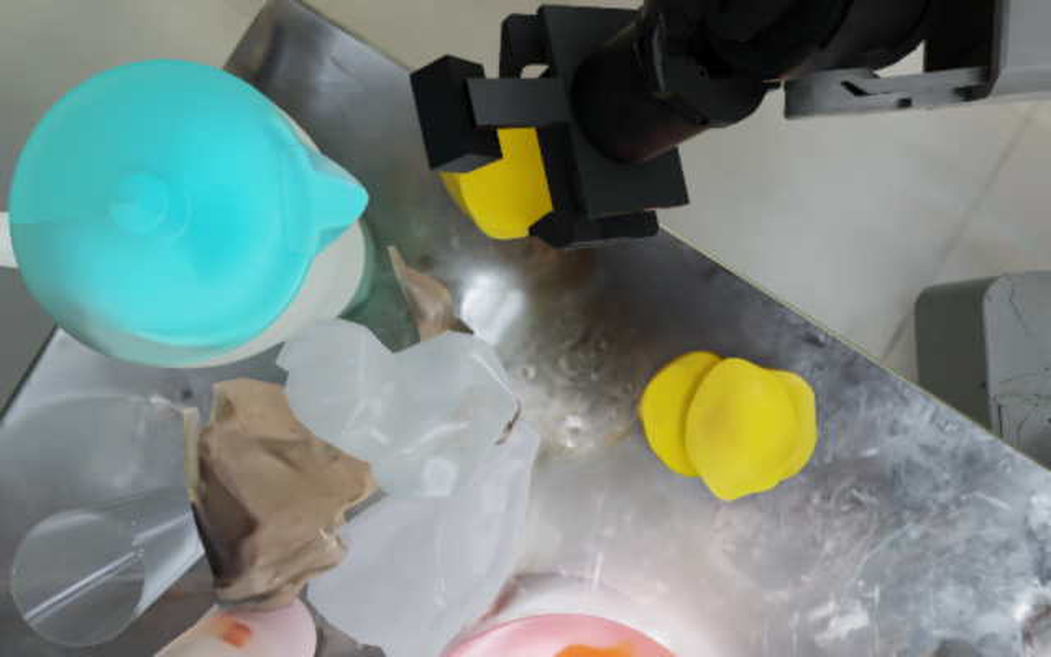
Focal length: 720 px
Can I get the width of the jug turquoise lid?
Roughly 139 mm.
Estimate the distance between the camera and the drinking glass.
Somewhere near 472 mm.
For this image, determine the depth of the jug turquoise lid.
305 mm or so.
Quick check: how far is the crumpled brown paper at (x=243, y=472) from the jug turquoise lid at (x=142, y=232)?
Looks like 194 mm.
